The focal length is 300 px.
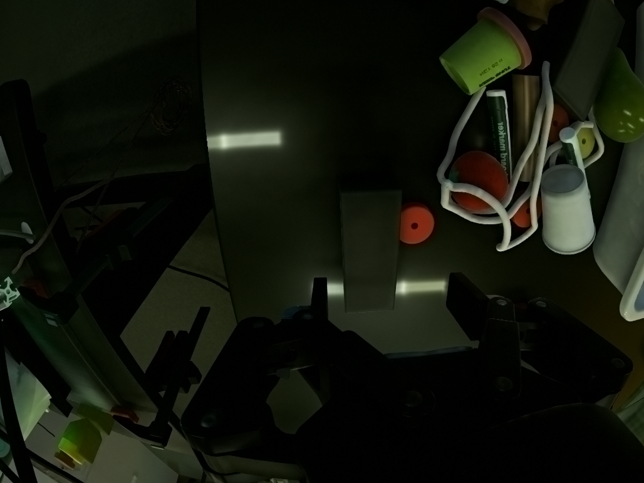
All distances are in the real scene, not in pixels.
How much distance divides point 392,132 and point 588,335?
0.192 meters

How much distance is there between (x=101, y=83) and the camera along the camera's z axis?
79.7 centimetres

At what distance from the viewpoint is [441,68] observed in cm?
19.4

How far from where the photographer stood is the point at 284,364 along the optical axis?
0.362 ft

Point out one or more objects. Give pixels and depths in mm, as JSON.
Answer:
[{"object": "dark grey block", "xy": [368, 257], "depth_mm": 248}, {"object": "green pear-shaped toy", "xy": [624, 109], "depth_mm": 144}, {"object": "white cup", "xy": [559, 189], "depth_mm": 198}, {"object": "white rope", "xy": [446, 199], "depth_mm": 211}]

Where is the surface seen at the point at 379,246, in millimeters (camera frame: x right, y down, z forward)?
(47, 4, 243)

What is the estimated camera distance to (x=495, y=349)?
0.255 feet

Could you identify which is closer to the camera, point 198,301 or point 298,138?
point 298,138

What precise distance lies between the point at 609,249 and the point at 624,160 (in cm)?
9.8

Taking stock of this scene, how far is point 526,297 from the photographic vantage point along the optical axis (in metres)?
0.308

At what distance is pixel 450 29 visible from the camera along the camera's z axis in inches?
6.97

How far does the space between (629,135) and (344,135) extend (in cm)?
25.9

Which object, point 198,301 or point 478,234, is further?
point 198,301

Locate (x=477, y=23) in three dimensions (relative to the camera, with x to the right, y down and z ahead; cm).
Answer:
(10.8, -15.1, 15.3)

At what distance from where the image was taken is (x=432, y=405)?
2.43 inches

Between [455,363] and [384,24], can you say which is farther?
[384,24]

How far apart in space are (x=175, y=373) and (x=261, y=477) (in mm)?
386

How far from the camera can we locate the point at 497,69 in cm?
15.8
